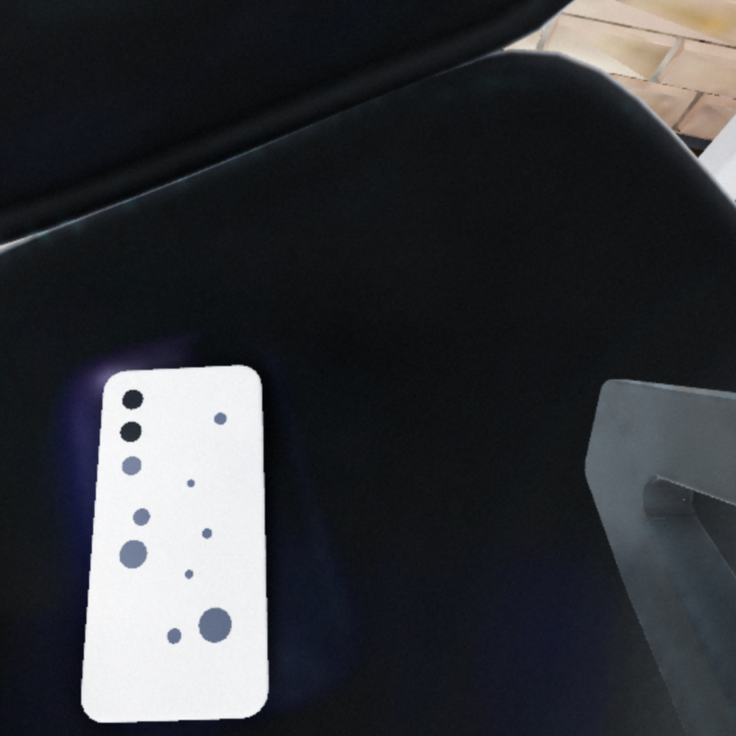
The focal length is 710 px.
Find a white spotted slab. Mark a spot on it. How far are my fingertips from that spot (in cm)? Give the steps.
Where the fingertips would meet: pixel (222, 425), depth ≈ 9.4 cm
White spotted slab: pixel (204, 594), depth ≈ 31.6 cm
Ahead = object depth - fingertip depth = 31.6 - 9.4 = 22.2 cm
Right of the fingertips ≈ -2.7 cm
Down from the fingertips ≈ 9.2 cm
Total distance = √(ahead² + right² + down²) = √(22.2² + (-2.7)² + 9.2²) = 24.2 cm
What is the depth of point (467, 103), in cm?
43.3
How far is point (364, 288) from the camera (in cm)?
38.8
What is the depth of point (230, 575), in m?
0.319
